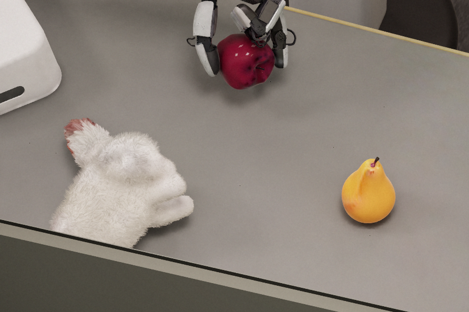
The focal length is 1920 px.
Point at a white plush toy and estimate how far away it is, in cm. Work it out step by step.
Location: (119, 170)
Edge pixels: (76, 175), (193, 201)
Apparent span = √((193 − 76)² + (201 − 175)²) = 120 px
Real span ≈ 15.8 cm
Distance = focal length × real span ÷ apparent span = 1920 × 15.8 ÷ 120 = 252.8 cm
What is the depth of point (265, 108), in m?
2.700
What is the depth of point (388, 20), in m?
3.526
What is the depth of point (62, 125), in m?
2.695
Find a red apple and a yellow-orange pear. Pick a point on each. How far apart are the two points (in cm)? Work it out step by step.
Red apple: at (239, 72), depth ≈ 262.6 cm
Yellow-orange pear: at (362, 188), depth ≈ 253.4 cm
Gap across the image ≈ 22.7 cm
Depth gap = 262.6 − 253.4 = 9.2 cm
Straight-line distance = √(gap across the image² + depth gap²) = √(22.7² + 9.2²) = 24.5 cm
